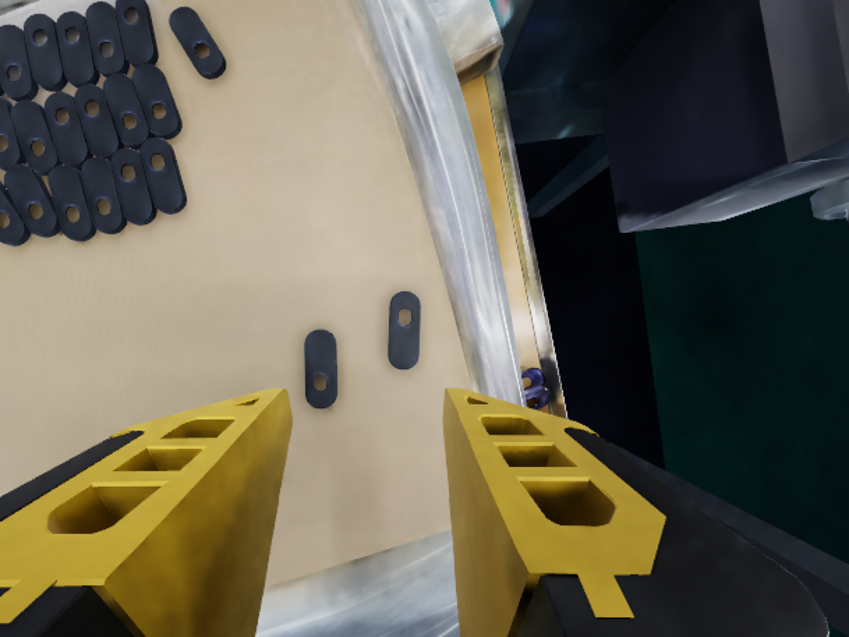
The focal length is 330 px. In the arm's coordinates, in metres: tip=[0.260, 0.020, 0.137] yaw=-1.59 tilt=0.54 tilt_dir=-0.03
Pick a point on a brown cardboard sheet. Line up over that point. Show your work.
Brown cardboard sheet: pixel (303, 116)
Where the gripper would land: (379, 361)
Gap right in the picture ≈ -0.050 m
Gap up in the picture ≈ 0.160 m
Picture right, in the arm's axes = (cos(yaw), sin(yaw)) = (cos(-1.59), sin(-1.59)) = (-0.019, -1.000)
Picture up, in the arm's axes = (-sin(yaw), cos(yaw)) = (1.000, -0.019)
Move = gap right × picture right + gap up × picture up = -0.050 × (-0.019, -1.000) + 0.160 × (1.000, -0.019) = (0.161, 0.047) m
Target = tip + move = (0.260, 0.020) + (0.161, 0.047) = (0.421, 0.067) m
Length of the move = √(0.161² + 0.047²) = 0.168 m
Lined up already (within 0.02 m)? 0.168 ≥ 0.02, so no
